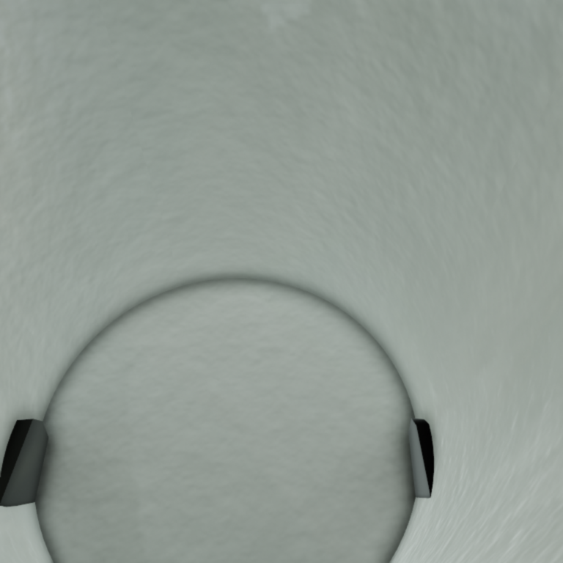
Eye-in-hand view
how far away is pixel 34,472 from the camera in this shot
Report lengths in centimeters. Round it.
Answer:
I'd estimate 9 cm.
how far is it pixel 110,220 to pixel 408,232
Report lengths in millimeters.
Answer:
Straight line: 45 mm.
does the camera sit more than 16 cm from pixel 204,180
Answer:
no
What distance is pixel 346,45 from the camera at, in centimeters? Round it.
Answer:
Roughly 7 cm from the viewpoint.
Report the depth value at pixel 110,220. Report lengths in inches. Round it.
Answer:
The depth is 4 in.
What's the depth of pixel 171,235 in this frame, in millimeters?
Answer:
About 103 mm.
